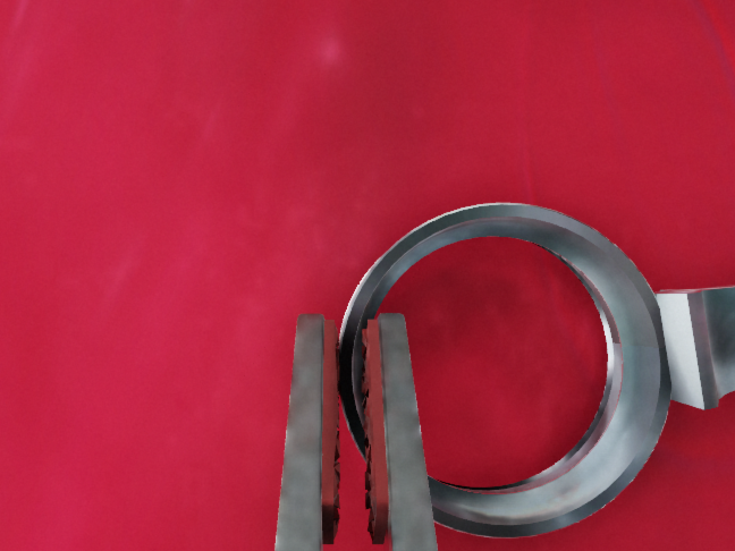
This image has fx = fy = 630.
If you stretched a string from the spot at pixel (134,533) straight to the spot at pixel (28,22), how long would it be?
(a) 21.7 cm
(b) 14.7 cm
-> (b) 14.7 cm
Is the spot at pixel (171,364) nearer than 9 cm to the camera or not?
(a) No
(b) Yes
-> (a) No
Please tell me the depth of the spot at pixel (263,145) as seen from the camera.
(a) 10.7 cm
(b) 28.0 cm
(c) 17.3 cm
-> (c) 17.3 cm
